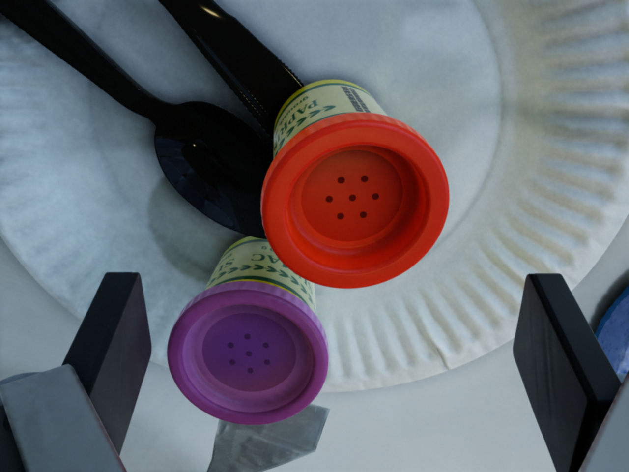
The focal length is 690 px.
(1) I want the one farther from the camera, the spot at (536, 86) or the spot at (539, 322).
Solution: the spot at (536, 86)
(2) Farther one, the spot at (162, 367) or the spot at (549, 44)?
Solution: the spot at (162, 367)
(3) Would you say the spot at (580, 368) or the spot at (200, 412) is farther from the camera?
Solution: the spot at (200, 412)
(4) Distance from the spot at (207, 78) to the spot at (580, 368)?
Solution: about 160 mm
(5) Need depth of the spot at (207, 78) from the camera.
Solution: about 231 mm
